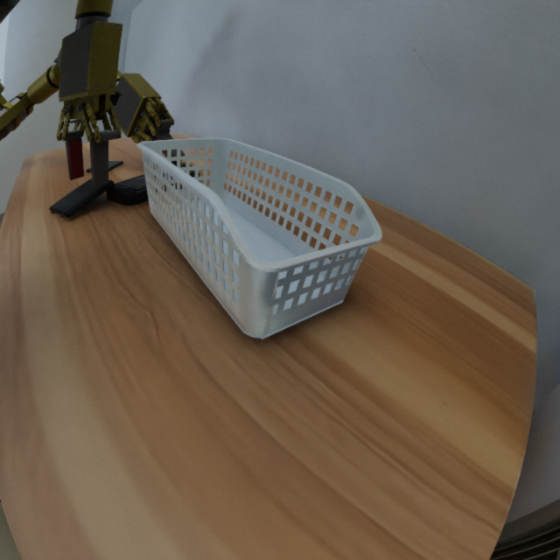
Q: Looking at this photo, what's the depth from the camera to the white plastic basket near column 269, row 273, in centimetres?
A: 14.9 cm.
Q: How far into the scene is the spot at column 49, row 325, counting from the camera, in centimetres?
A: 15.5 cm.
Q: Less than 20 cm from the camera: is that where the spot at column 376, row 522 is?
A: Yes.
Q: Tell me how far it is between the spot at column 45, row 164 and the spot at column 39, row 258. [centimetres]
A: 54.0 cm.
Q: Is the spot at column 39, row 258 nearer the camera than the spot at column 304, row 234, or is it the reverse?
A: The spot at column 39, row 258.
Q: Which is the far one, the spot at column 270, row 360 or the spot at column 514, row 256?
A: The spot at column 514, row 256.
